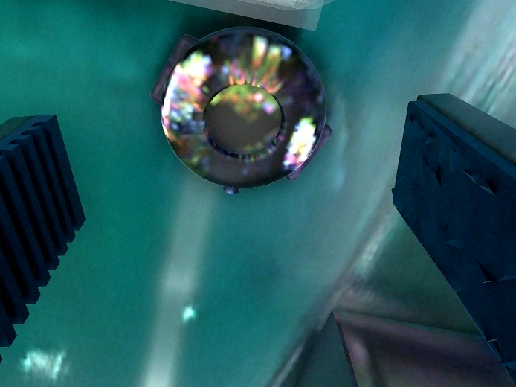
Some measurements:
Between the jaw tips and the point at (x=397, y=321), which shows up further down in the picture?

the point at (x=397, y=321)

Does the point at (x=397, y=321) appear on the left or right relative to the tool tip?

right

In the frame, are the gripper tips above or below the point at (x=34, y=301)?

above

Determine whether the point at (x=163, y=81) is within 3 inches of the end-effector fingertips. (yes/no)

yes

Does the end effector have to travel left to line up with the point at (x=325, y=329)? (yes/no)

no

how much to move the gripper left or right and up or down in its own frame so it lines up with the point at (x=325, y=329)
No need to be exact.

right by 4 centimetres and down by 9 centimetres

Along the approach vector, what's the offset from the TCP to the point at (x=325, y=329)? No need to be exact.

4 centimetres

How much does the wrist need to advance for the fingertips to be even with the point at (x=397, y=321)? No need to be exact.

4 centimetres

